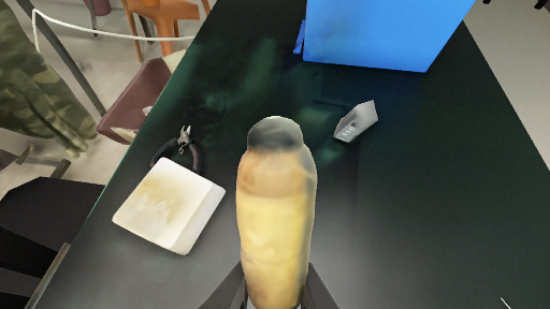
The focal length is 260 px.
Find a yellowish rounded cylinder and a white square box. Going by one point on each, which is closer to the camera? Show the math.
Yellowish rounded cylinder: at (285, 245), depth: about 7.6 cm
White square box: at (165, 191), depth: about 27.7 cm
Compare the depths: 7.6 < 27.7
Answer: yellowish rounded cylinder
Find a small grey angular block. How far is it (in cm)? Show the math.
Location: (367, 111)
Edge pixels: (348, 112), (362, 131)
Apparent size = sqrt((362 - 348)^2 + (131 - 112)^2) = 24 px
Physical size: about 3.6 cm
Depth = focal length * physical size / apparent size = 260 * 3.6 / 24 = 39.0 cm
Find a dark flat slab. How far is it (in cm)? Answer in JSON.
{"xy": [61, 253], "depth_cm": 27.3}
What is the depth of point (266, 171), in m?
0.07
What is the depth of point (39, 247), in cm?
55.1
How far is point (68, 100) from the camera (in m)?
0.85
